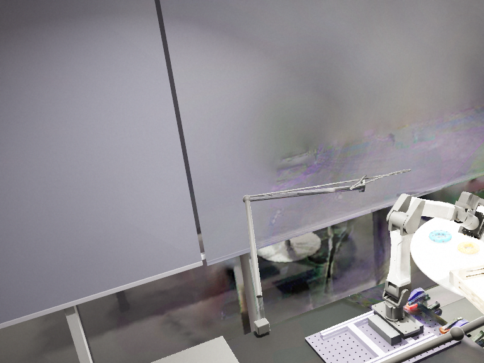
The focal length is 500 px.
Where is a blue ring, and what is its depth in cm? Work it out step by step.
Pixel: (439, 232)
Edges: (428, 236), (451, 236)
Size in pixels = 451 - 428 = 23 px
Actual size ≈ 9.6 cm
Depth = focal length * actual size / size in pixels = 500 * 9.6 / 23 = 208.7 cm
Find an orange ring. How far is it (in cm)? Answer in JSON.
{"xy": [476, 247], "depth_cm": 208.3}
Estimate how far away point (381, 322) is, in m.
1.843
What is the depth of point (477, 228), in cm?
191.8
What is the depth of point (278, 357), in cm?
181.8
